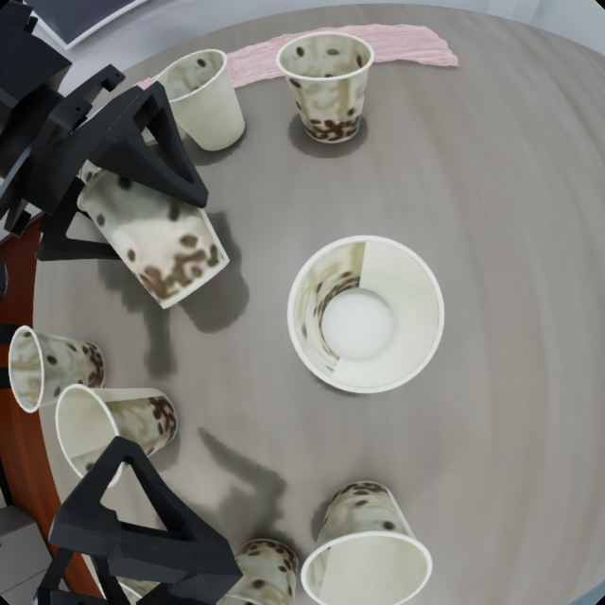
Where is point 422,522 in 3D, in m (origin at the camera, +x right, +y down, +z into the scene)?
(0.106, 0.194, 0.189)

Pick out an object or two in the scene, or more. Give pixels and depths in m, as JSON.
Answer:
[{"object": "cream paper cup", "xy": [205, 103], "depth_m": 0.199}]

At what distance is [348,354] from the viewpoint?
21.8cm

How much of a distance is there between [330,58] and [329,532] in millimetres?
370

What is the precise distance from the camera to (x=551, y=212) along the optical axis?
0.692 ft

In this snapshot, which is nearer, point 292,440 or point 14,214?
point 14,214

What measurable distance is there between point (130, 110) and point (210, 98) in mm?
138

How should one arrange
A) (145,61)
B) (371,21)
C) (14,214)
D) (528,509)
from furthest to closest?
(145,61)
(371,21)
(528,509)
(14,214)

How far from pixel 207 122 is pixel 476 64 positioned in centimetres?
36.2

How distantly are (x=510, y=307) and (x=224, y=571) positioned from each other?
26.6 cm

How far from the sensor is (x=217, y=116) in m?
0.22

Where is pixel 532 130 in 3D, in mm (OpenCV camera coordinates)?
(275, -205, 225)

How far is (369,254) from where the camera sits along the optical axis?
0.16 meters

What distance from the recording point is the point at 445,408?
20.4 centimetres

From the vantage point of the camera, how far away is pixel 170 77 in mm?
204

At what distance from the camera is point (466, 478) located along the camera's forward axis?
19.1cm

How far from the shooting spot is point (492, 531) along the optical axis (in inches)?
6.85

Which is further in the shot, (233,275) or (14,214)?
(233,275)
